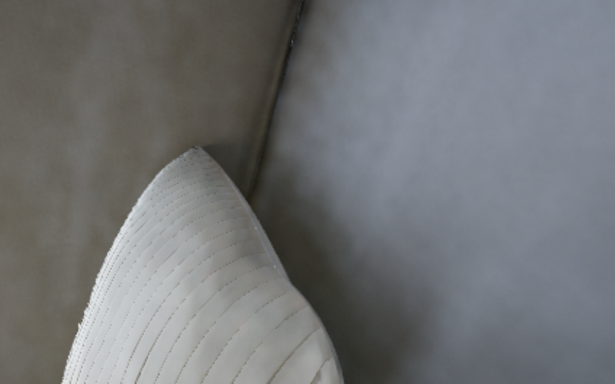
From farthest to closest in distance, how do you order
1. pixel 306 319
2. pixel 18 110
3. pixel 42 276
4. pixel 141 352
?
pixel 42 276 → pixel 18 110 → pixel 141 352 → pixel 306 319

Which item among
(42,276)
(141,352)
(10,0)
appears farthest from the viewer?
(42,276)

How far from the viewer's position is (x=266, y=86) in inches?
12.45

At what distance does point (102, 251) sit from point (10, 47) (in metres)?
0.22

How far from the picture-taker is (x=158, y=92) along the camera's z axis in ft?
0.89

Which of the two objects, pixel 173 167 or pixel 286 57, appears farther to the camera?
pixel 286 57

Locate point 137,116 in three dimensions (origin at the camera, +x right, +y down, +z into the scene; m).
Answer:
(-0.177, -0.076, 0.272)

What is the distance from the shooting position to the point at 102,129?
0.876 feet

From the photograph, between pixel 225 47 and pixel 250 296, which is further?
pixel 225 47

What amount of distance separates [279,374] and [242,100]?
0.27 m

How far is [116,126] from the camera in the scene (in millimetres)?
270

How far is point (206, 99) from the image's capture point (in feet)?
0.94

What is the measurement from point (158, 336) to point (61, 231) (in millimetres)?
275

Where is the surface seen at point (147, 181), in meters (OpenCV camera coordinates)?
(-0.186, -0.012, 0.298)

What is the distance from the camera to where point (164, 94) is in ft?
0.89

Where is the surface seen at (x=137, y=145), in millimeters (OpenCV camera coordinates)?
(-185, -49, 281)

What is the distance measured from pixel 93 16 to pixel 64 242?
0.815 ft

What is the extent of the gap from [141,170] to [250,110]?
0.450ft

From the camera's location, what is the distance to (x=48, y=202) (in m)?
0.28

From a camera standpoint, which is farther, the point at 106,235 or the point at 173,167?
the point at 106,235

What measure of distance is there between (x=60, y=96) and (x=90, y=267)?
20.6 cm

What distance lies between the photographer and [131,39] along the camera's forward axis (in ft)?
0.82

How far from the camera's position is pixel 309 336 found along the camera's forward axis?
105 mm
